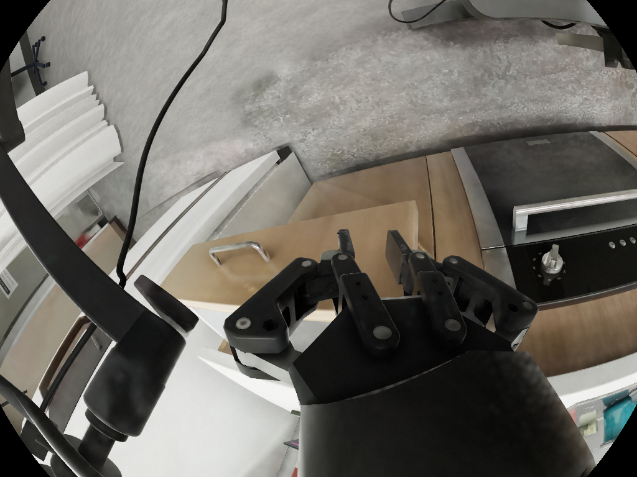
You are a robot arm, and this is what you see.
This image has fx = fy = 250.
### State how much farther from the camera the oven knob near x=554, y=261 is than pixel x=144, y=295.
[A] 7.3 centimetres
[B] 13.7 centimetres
[B]

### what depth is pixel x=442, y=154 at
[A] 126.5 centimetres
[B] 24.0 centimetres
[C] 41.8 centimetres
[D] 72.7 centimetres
[D]

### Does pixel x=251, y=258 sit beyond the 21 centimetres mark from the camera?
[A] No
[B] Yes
[B]

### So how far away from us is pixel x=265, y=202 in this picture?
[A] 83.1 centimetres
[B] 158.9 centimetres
[A]

